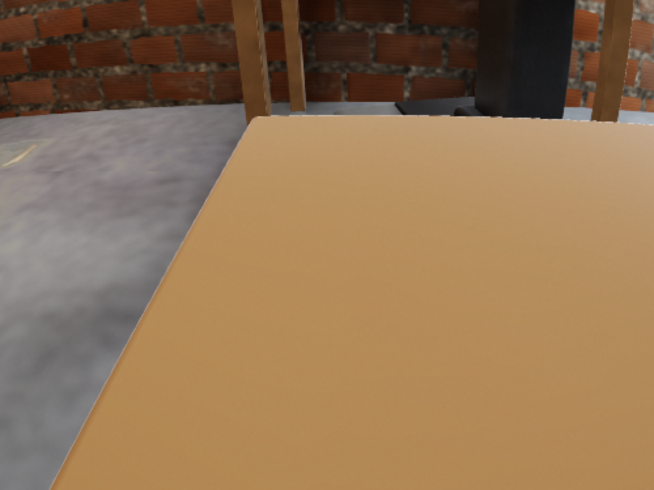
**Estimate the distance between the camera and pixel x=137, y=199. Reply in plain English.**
The depth at pixel x=137, y=199 is 100.8 cm.

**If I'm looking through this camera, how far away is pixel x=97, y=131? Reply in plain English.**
In this image, the depth of pixel x=97, y=131 is roughly 136.9 cm.

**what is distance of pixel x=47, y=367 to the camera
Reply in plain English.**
Pixel x=47, y=367 appears at a camera distance of 60.8 cm.

